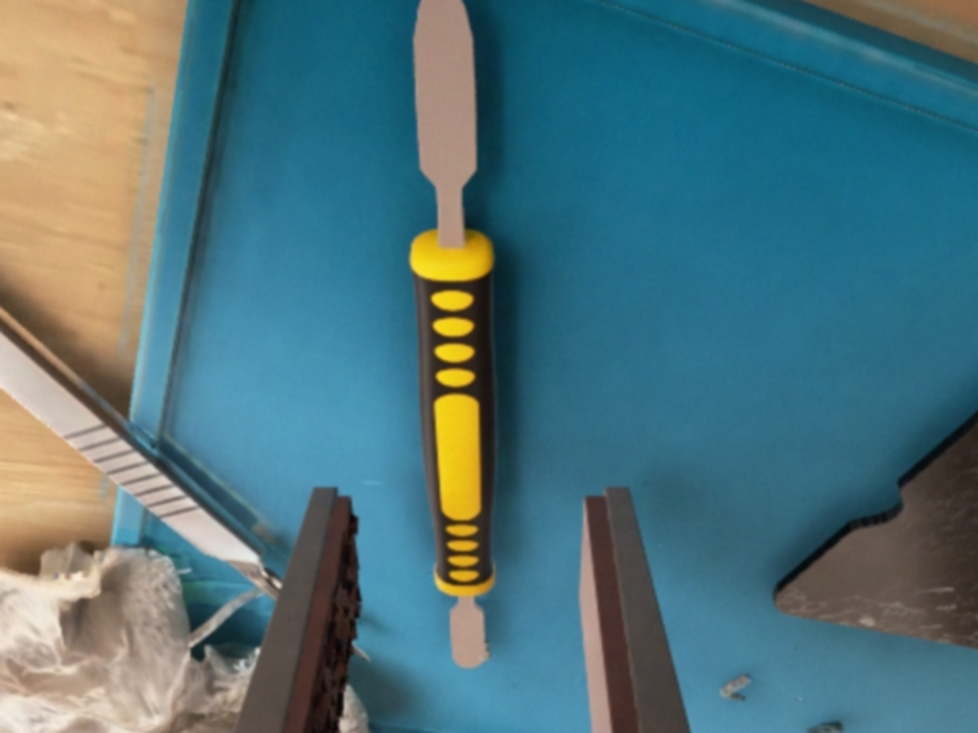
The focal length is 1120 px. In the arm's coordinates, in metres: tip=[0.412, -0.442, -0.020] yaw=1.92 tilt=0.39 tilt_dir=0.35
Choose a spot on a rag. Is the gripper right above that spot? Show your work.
Rag: at (68, 650)
Going straight down, the gripper lands at: (473, 489)
Offset right in the image ~ -0.073 m
Offset up in the image ~ -0.040 m
Image right, in the arm's axes = (cos(yaw), sin(yaw)) = (cos(1.92), sin(1.92)) = (-0.342, 0.940)
Image up, in the arm's axes = (-sin(yaw), cos(yaw)) = (-0.940, -0.342)
Move = offset right * image right + offset up * image up = -0.073 * (-0.342, 0.940) + (-0.040) * (-0.940, -0.342) = (0.063, -0.055) m
Goal = tip + move = (0.412, -0.442) + (0.063, -0.055) = (0.475, -0.497) m
Length of the move = sqrt(0.063**2 + (-0.055)**2) = 0.084 m
Lined up (within 0.02 m)? 0.084 >= 0.02, so no
